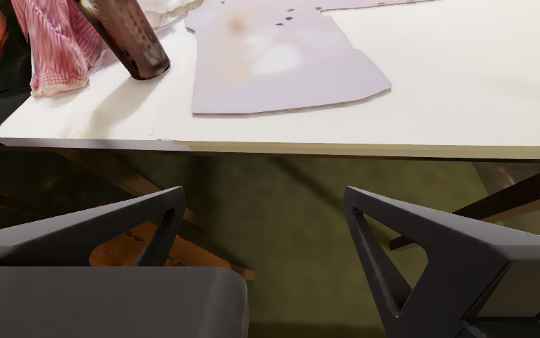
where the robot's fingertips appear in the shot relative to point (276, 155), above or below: Below
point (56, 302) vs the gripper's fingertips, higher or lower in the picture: Lower
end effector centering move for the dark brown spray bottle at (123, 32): 0.199 metres left and 0.121 metres up
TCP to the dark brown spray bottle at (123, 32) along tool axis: 0.218 metres
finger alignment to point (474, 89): 0.249 metres right and 0.052 metres up
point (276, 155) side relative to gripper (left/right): Right
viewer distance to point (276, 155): 0.313 metres
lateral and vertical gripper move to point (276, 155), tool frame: 0.015 metres right and 0.052 metres down
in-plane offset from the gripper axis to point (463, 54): 0.273 metres right and 0.093 metres up
